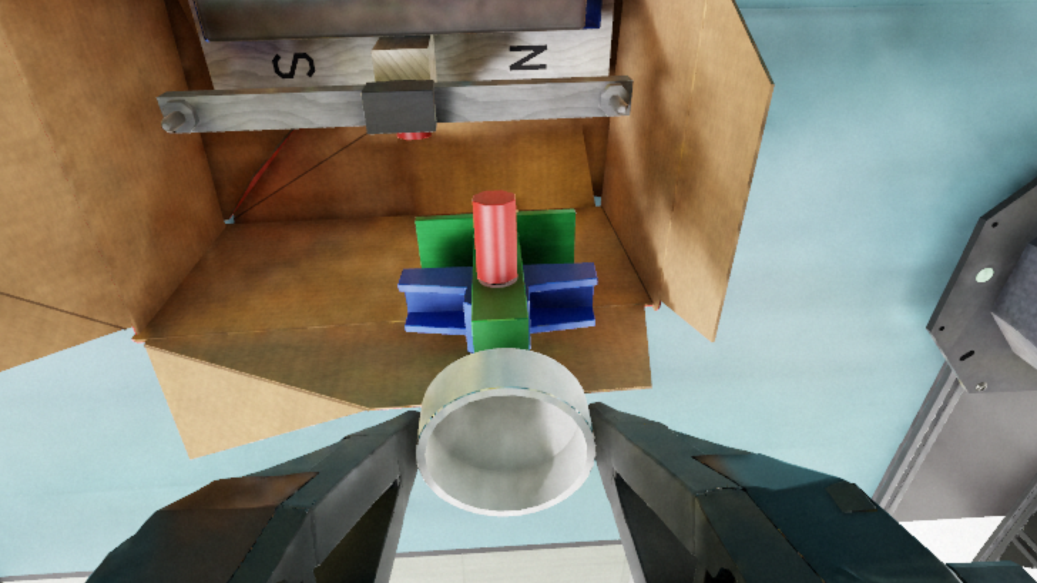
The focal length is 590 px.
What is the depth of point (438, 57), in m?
0.305
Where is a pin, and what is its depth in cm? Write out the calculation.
Pixel: (496, 223)
Endpoints: (493, 191), (497, 284)
Span in the image = √((497 - 493)² + (284 - 191)²) = 93 px
True span ≈ 2.9 cm
Distance from the camera = focal length · true span / span in the image = 590 · 2.9 / 93 = 18.4 cm
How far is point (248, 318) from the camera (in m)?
0.280
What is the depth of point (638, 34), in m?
0.289
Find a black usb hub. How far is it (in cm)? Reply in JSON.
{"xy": [220, 9], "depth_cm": 24.4}
